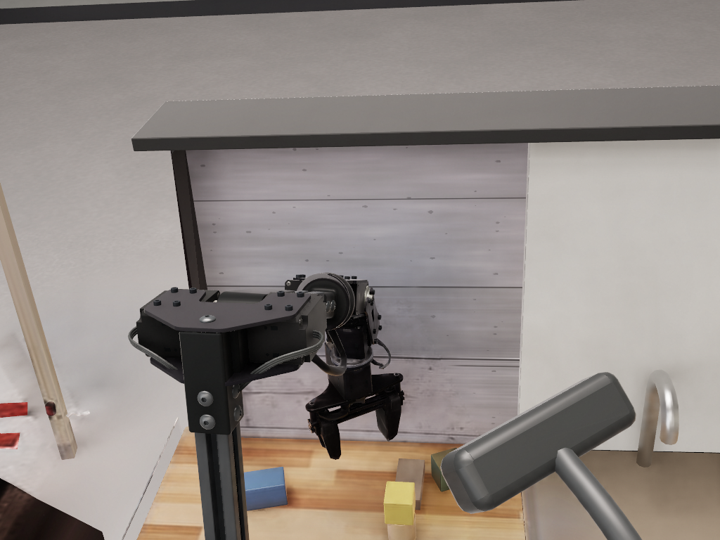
The yellow block near [394, 508] appears at a camera distance of 79.0 cm.
The nearer to the camera, of the surface at [278, 337] and the surface at [631, 94], is the surface at [278, 337].
Depth-wise, of the surface at [191, 510] and the surface at [195, 416], the nearer is the surface at [195, 416].
